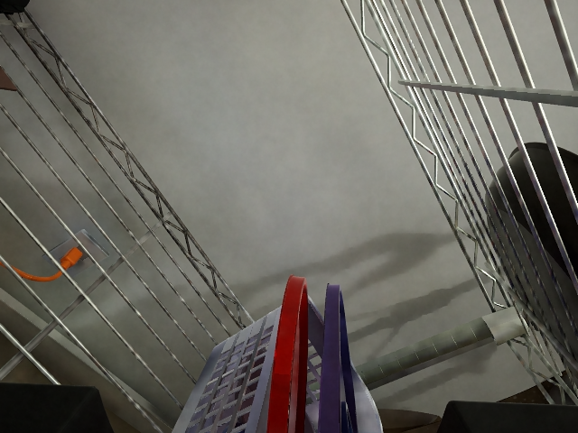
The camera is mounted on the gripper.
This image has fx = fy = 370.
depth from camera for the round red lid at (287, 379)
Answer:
About 20.3 cm.
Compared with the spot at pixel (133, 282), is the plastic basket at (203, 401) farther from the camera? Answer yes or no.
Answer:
No.
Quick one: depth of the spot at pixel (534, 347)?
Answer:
About 42.0 cm.
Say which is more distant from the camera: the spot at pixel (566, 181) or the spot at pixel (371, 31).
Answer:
The spot at pixel (371, 31).
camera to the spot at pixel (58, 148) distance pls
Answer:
About 68.1 cm.
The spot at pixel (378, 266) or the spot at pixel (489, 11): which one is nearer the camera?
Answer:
The spot at pixel (489, 11).
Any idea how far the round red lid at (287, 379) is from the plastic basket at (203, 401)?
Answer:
About 16.7 cm.
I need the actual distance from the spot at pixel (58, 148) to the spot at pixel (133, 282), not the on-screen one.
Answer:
About 32.8 cm.
